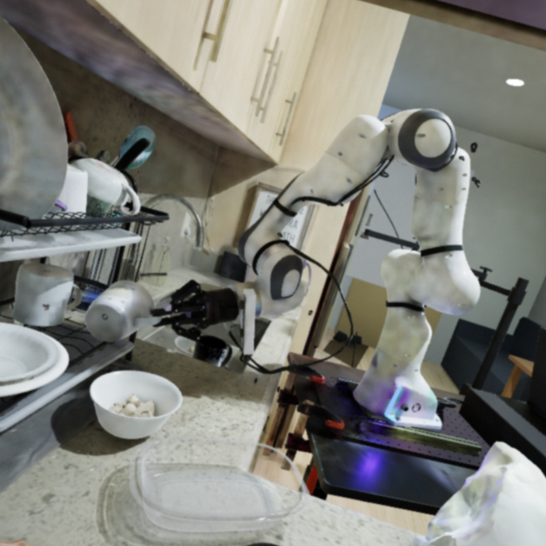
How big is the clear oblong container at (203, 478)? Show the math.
Real size ≈ 25.0 cm
Edge pixels: (129, 484), (304, 484)
Size in the image = 304 - 129 = 175 px
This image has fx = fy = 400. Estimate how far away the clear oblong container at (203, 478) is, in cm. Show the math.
Distance from the camera = focal length * real size / size in the image = 400 * 25.0 / 175 = 57.1 cm
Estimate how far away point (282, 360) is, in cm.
118.1
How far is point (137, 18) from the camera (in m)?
0.510
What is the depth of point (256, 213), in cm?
190.3
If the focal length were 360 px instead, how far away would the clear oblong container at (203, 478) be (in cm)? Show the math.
Distance from the camera = focal length * real size / size in the image = 360 * 25.0 / 175 = 51.4 cm
